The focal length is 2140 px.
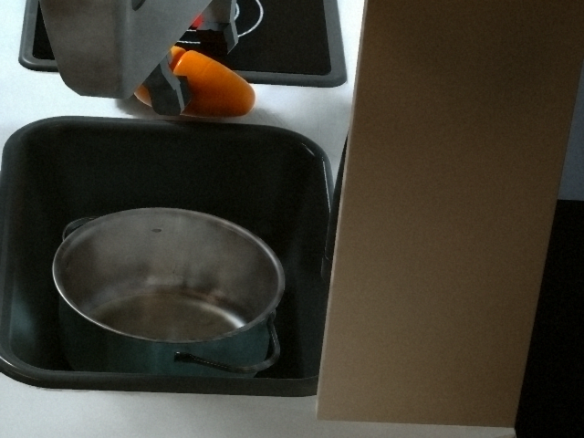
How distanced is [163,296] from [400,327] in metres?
0.234

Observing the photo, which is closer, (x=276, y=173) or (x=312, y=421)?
(x=312, y=421)

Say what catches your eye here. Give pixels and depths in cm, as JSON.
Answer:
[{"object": "silver metal pot", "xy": [209, 281], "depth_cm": 117.3}]

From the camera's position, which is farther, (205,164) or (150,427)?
(205,164)

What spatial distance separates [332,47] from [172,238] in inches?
7.78

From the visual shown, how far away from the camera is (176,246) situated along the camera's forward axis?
1.166 metres

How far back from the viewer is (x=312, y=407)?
101.0 cm

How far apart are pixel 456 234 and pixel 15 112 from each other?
354mm

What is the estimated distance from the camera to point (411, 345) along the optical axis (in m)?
0.980

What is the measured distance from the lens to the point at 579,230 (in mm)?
2171

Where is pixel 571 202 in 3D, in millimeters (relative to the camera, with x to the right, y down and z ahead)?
(289, -17, 2215)

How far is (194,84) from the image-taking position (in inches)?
47.12

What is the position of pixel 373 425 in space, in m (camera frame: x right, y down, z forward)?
(0.038, 0.097, 1.003)

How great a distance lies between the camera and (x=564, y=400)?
1934mm

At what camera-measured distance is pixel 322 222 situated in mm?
1138

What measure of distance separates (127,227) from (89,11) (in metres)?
0.132

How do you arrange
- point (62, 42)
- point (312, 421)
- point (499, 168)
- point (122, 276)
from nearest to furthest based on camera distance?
point (499, 168), point (312, 421), point (62, 42), point (122, 276)

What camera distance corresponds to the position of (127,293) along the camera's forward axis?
1.171 meters
